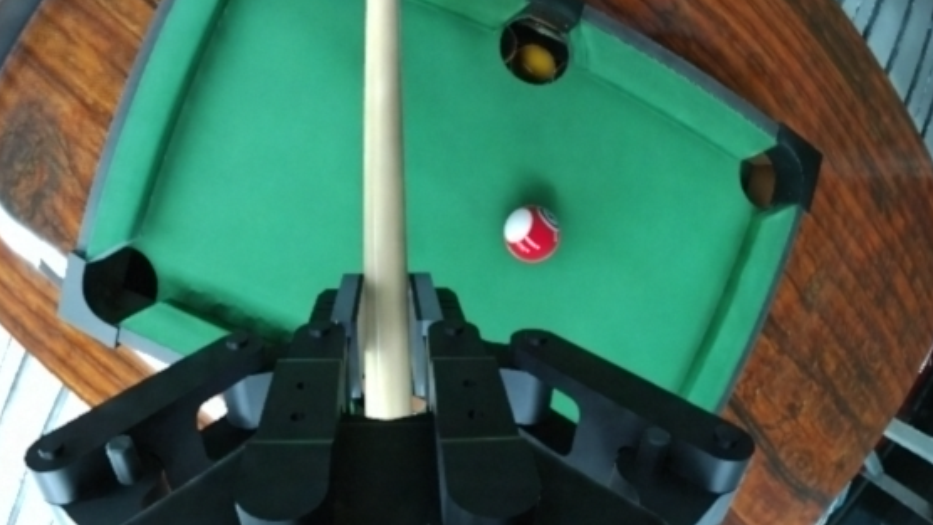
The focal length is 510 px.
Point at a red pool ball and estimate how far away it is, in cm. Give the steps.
Location: (529, 228)
Opposite edges: (532, 204), (532, 261)
Size in the image = 261 - 204 = 57 px
Actual size ≈ 2.4 cm
Depth = focal length * actual size / size in the image = 510 * 2.4 / 57 = 21.5 cm
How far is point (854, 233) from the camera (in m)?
0.301
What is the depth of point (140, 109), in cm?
19.8
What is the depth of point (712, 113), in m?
0.210
